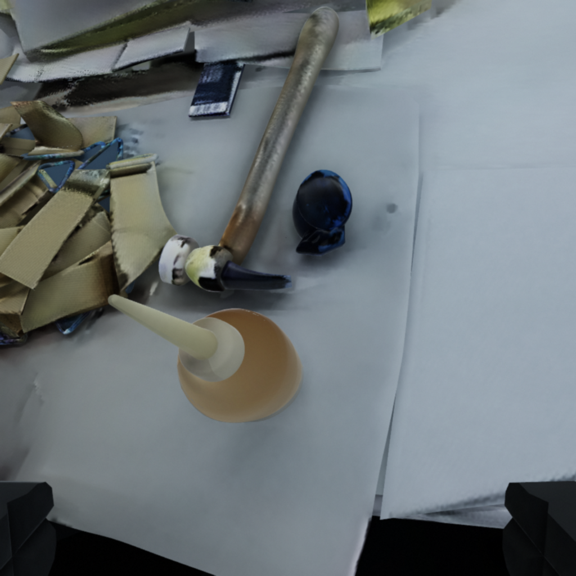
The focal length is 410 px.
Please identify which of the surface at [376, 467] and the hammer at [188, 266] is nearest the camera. The nearer one is the surface at [376, 467].
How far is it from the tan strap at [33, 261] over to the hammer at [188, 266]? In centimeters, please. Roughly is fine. The distance is about 13 centimeters.
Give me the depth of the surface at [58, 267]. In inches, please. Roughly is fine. Approximately 13 inches.
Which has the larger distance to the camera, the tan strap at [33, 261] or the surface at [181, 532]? My answer is the tan strap at [33, 261].
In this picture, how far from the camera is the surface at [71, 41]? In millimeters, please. The depth is 411 millimeters.
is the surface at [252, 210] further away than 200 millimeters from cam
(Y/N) Y
